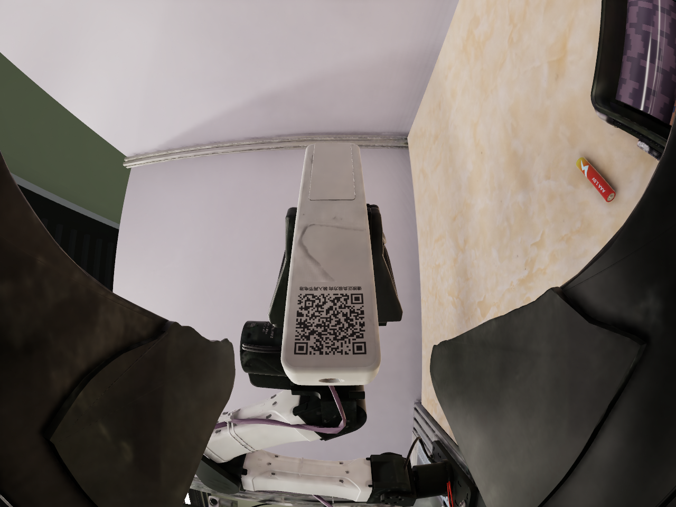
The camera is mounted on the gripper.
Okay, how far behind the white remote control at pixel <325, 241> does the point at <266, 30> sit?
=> Approximately 0.302 metres.
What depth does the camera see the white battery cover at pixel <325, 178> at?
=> Approximately 0.164 metres.
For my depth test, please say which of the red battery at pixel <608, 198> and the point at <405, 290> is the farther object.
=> The point at <405, 290>.
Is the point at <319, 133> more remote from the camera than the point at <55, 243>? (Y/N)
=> Y.
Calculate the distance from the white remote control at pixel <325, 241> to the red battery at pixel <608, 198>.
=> Approximately 0.198 metres.
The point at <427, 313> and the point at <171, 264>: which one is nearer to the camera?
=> The point at <427, 313>.
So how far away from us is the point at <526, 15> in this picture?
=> Approximately 0.193 metres.
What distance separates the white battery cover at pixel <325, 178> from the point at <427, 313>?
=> Approximately 0.546 metres.
